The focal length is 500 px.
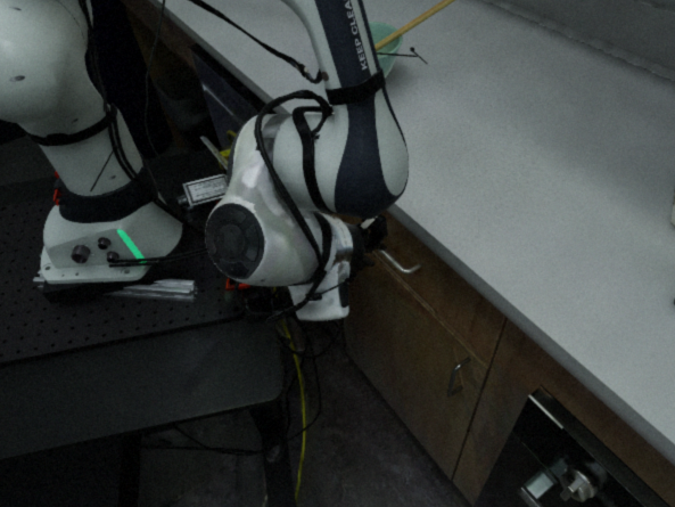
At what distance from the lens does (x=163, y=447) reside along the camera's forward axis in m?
1.321

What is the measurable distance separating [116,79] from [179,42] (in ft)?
2.349

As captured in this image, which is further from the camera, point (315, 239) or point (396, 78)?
point (396, 78)

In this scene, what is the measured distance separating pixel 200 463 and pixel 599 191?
48.12 inches

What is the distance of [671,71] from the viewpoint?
934 mm

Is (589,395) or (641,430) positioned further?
(589,395)

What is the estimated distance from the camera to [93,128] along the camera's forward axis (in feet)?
2.029

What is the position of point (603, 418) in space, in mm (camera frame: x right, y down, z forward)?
(329, 204, 604)

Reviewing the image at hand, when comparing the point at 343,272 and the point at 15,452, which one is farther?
the point at 15,452

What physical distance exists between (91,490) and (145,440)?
0.223m

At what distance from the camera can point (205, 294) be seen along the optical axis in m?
0.797

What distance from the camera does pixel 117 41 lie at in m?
1.953

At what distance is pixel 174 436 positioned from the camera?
1.448m

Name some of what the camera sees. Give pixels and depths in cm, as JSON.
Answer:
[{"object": "cupboard door", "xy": [419, 367], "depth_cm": 103.8}, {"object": "spatula", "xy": [450, 0], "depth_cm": 88.6}, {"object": "oven knob", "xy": [586, 484], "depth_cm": 63.8}]

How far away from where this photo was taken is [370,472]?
1.341 m

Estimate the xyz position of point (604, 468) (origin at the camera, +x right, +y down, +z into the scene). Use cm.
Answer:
(33.4, 26.9, 60.9)

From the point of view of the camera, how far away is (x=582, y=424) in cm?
64.9

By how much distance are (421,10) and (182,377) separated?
3.241 ft
